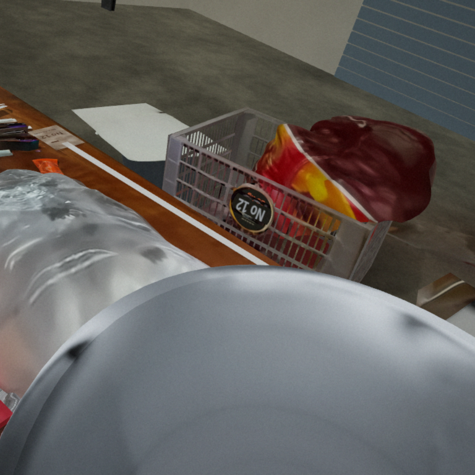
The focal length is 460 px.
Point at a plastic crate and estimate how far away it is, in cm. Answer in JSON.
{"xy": [249, 212], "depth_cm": 89.1}
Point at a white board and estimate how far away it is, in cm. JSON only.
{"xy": [138, 130], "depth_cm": 117.0}
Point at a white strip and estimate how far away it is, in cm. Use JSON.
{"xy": [80, 152], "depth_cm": 62.2}
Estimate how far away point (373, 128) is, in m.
0.890
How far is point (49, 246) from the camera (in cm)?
36.2
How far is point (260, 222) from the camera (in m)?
0.886
